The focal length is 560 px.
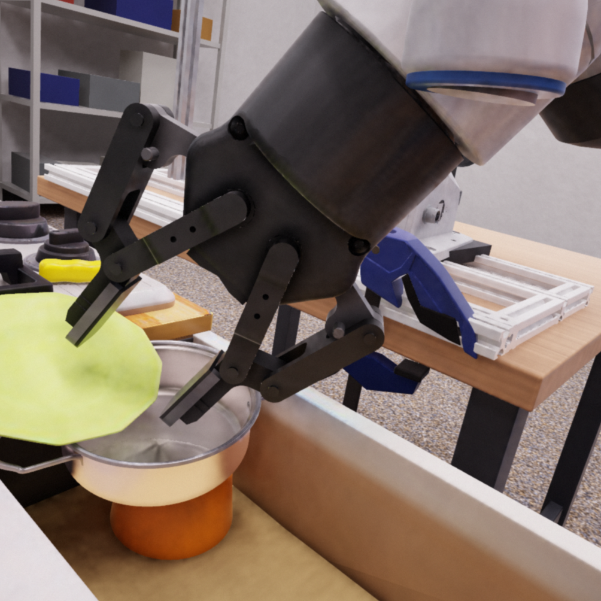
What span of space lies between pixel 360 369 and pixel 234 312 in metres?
1.48

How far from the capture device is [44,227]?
405 millimetres

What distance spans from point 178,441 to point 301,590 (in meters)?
0.10

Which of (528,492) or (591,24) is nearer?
(591,24)

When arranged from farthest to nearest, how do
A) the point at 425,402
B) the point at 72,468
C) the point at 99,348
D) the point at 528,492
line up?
1. the point at 425,402
2. the point at 528,492
3. the point at 99,348
4. the point at 72,468

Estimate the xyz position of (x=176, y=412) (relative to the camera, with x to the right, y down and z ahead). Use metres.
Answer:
(-0.055, 0.050, 0.248)

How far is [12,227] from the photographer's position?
1.267 feet

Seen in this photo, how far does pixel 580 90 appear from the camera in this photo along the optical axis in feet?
0.85

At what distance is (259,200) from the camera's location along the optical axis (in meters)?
0.21

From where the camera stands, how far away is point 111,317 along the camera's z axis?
11.61 inches

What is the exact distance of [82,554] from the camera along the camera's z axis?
10.74 inches

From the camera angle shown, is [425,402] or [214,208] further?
[425,402]

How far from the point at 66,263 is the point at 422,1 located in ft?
0.89

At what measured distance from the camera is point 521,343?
1.296 ft

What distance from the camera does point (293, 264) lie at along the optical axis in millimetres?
212

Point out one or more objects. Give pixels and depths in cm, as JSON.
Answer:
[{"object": "stove knob", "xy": [23, 224], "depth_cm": 39.1}]

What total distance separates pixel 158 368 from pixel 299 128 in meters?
0.15

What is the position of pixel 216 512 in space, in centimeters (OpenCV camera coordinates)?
(-4.3, 10.9, 28.6)
